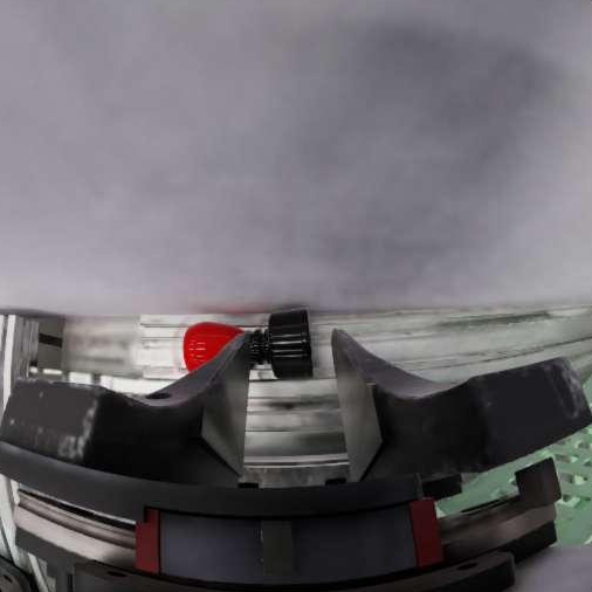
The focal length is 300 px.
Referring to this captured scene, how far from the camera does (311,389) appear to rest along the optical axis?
0.523 feet

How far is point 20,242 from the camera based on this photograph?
70 millimetres

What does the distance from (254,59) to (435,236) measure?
0.068 meters

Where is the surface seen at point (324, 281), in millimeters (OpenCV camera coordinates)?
(11, -6, 117)

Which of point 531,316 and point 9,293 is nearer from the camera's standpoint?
point 9,293

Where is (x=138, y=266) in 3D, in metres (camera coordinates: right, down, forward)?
(-0.056, -0.011, 0.097)

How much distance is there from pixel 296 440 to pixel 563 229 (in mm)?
187

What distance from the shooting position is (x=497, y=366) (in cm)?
15.9

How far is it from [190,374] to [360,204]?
0.234 ft

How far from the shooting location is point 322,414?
15.5 cm

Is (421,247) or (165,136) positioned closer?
(165,136)

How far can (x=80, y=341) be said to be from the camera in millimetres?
207

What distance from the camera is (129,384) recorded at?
0.526 feet

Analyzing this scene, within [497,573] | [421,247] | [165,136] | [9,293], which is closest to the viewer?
[497,573]

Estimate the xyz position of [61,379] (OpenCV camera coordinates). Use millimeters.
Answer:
(-164, 58, 160)

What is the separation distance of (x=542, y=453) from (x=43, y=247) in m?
0.240

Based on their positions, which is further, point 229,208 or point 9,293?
point 9,293

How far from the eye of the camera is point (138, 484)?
24 millimetres

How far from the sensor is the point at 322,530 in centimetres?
2.3

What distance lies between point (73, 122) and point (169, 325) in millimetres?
183

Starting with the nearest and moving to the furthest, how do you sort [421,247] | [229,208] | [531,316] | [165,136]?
[165,136], [229,208], [421,247], [531,316]

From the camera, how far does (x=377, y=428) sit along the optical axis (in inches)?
2.70

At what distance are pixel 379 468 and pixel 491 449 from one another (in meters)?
0.056
